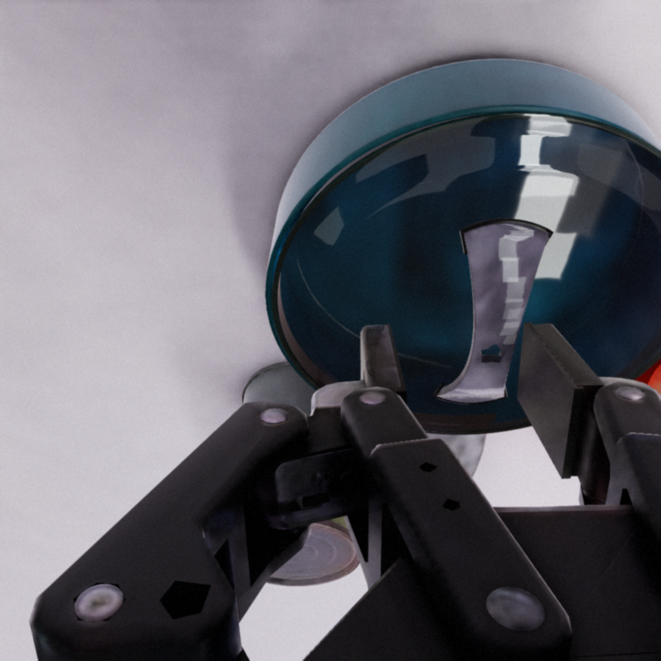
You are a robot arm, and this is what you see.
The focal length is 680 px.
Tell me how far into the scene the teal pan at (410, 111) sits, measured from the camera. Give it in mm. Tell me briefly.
Estimated at 145mm.
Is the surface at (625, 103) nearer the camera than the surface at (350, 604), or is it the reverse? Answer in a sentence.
The surface at (625, 103) is closer to the camera.
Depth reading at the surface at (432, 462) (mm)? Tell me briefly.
Looks like 98mm.
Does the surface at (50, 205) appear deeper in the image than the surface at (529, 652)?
yep
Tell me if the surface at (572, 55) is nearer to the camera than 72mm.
nope
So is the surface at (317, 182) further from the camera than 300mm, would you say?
nope
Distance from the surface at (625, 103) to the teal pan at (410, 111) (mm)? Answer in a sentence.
My estimate is 55mm.
